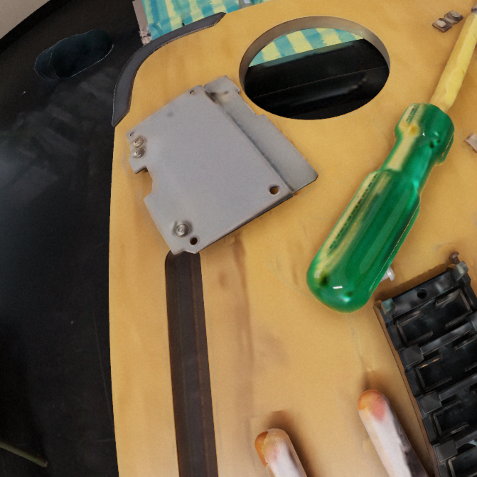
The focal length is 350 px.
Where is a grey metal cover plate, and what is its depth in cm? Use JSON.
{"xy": [232, 178], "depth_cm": 14.9}
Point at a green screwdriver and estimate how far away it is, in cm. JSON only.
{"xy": [383, 201], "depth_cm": 10.4}
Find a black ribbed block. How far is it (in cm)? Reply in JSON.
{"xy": [451, 316], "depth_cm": 10.2}
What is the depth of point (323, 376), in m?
0.119
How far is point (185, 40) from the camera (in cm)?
20.2
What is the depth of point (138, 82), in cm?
20.6
